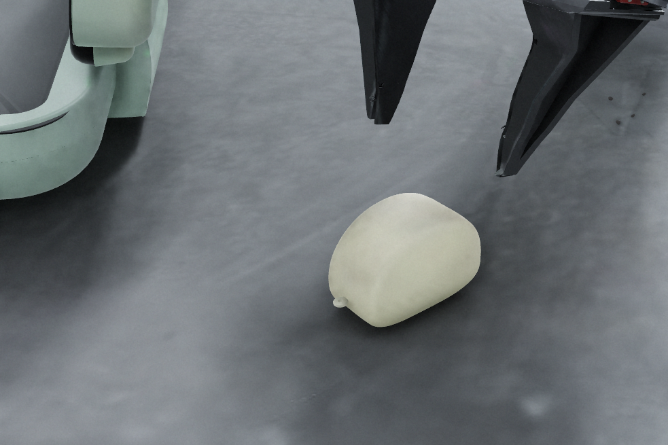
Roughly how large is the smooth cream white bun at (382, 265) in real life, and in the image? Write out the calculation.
True size ≈ 6.5 cm
Edge pixels: (331, 292), (468, 221)
Size in pixels = √((468 - 331)² + (292 - 221)²) = 154 px
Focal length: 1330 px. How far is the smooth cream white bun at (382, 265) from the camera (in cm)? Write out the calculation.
Depth = focal length × true size / size in pixels = 1330 × 6.5 / 154 = 56.1 cm
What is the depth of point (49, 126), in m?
0.595
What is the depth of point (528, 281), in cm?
58.4
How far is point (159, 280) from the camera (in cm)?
58.8
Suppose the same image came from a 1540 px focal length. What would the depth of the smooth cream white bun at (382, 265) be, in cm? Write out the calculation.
Depth = focal length × true size / size in pixels = 1540 × 6.5 / 154 = 65.0 cm
